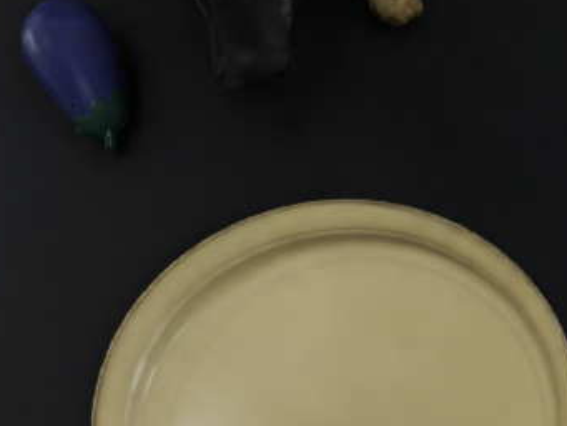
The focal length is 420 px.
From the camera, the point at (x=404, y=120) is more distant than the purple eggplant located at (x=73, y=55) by 34 millimetres.
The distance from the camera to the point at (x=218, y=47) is 134 millimetres.
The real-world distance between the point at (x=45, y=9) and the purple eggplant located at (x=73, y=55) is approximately 29 millimetres.
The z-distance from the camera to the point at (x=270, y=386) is 120 millimetres.
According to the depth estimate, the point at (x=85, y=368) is 133 millimetres from the camera.
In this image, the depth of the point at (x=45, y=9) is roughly 139 millimetres.
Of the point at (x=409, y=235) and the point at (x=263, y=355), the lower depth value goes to the point at (x=263, y=355).
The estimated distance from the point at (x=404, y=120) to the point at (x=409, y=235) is 52 millimetres.
